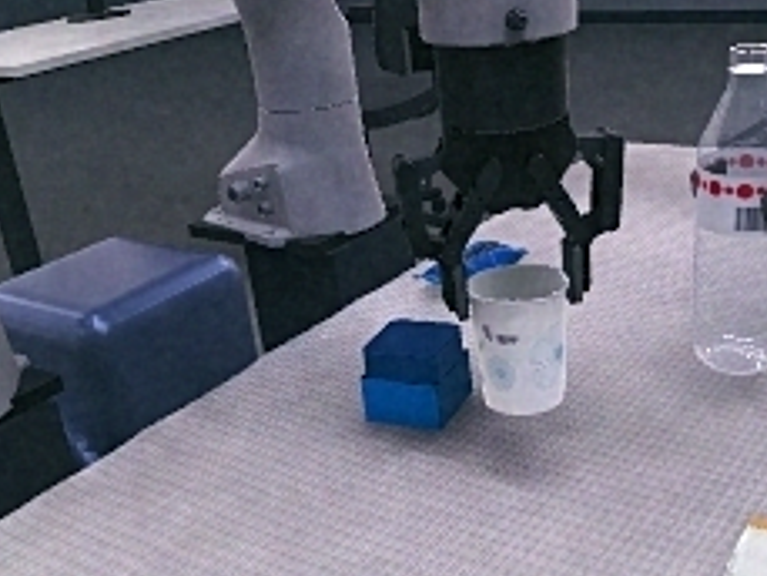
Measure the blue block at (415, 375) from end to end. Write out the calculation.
True span ≈ 8.5 cm
Endpoints: (361, 375), (472, 375)
Span in pixels = 472 - 361 = 111 px
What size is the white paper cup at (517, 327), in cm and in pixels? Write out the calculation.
True span ≈ 9.8 cm
Endpoints: (517, 265), (517, 414)
Span in pixels = 414 - 265 = 149 px
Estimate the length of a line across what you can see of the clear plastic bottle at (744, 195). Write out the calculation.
True span ≈ 22.3 cm
Endpoints: (739, 374), (750, 43)
Span in pixels = √((750 - 739)² + (374 - 43)²) = 331 px
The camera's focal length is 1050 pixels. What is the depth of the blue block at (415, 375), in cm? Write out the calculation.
Depth = focal length × true span / span in pixels = 1050 × 8.5 / 111 = 80.4 cm
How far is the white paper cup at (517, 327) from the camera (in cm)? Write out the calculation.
Depth = focal length × true span / span in pixels = 1050 × 9.8 / 149 = 69.1 cm
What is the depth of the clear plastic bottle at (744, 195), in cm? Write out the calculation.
Depth = focal length × true span / span in pixels = 1050 × 22.3 / 331 = 70.7 cm
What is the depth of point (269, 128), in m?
1.142
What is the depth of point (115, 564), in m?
0.650
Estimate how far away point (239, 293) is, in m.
1.086
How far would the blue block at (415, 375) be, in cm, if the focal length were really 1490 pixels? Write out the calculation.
Depth = focal length × true span / span in pixels = 1490 × 8.5 / 111 = 114.1 cm
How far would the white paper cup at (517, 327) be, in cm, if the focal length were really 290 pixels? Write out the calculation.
Depth = focal length × true span / span in pixels = 290 × 9.8 / 149 = 19.1 cm
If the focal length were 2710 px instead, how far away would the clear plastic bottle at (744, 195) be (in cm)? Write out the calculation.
Depth = focal length × true span / span in pixels = 2710 × 22.3 / 331 = 182.6 cm
